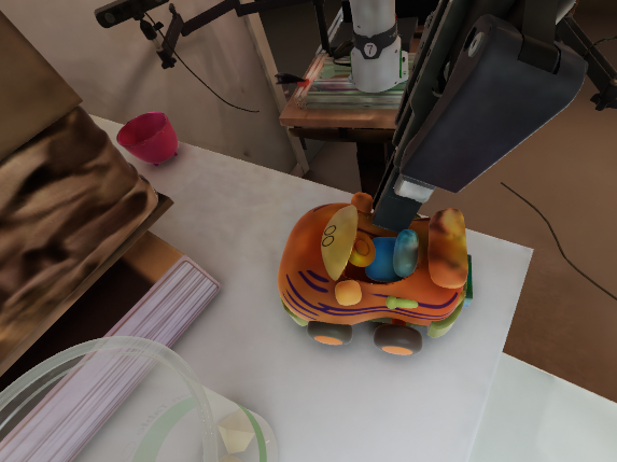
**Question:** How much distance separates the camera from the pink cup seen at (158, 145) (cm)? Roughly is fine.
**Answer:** 31

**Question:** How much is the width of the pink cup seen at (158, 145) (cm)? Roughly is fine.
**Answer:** 5

